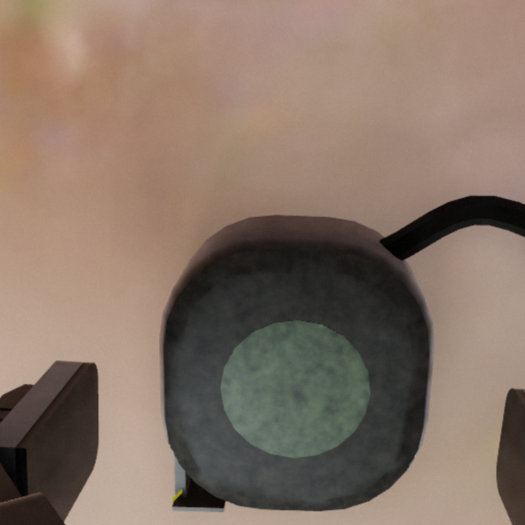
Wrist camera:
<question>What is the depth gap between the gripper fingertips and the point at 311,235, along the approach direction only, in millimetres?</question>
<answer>10 mm.</answer>
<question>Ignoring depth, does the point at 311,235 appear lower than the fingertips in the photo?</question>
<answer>Nope.</answer>
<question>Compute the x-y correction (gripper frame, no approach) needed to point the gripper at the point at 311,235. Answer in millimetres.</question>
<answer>Right 2 mm, then up 34 mm.</answer>
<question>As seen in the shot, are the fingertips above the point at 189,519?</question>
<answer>Yep.</answer>
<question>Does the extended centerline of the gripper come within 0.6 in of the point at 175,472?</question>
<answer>Nope.</answer>
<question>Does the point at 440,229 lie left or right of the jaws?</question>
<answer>Right.</answer>
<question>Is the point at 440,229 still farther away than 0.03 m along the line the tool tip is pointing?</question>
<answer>Nope.</answer>
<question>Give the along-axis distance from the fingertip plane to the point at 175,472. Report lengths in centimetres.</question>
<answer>1.4 cm.</answer>
